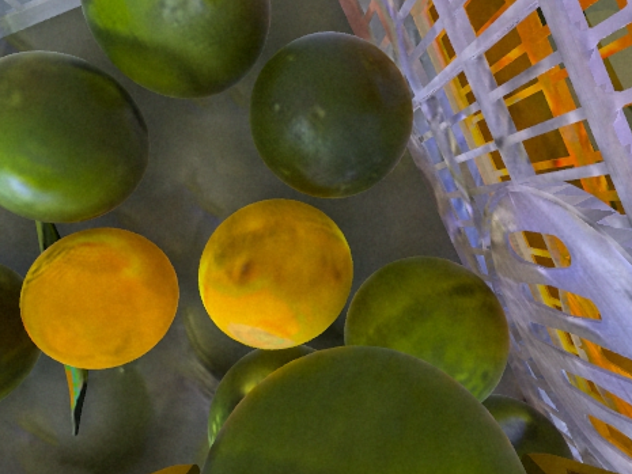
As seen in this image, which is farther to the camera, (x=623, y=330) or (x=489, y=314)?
(x=489, y=314)

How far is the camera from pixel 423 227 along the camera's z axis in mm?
195

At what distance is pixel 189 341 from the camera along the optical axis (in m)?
0.188

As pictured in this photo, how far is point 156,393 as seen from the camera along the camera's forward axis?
18.9 centimetres

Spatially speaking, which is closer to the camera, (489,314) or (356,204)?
(489,314)

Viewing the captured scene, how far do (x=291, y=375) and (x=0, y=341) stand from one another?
121 mm

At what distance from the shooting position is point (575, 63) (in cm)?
8.8

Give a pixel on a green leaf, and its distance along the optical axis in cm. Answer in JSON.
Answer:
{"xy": [78, 379], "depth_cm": 18.3}

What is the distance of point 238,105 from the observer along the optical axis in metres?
0.184

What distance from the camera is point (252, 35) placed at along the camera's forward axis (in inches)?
5.59

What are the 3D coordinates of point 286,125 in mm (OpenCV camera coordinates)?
(-9, -35, 136)

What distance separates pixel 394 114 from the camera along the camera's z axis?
0.453 ft

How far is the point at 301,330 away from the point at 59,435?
12.6 cm

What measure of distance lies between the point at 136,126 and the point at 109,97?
0.49 inches

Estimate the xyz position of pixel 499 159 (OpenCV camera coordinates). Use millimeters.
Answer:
(87, -36, 198)

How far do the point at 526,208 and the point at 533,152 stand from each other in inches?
3.23

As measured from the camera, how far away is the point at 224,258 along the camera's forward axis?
0.462 ft

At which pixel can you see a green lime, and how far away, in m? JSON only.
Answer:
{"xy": [97, 156], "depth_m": 0.136}

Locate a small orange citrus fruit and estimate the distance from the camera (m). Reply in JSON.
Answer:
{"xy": [80, 289], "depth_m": 0.136}

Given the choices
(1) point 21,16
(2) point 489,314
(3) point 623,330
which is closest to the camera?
(3) point 623,330
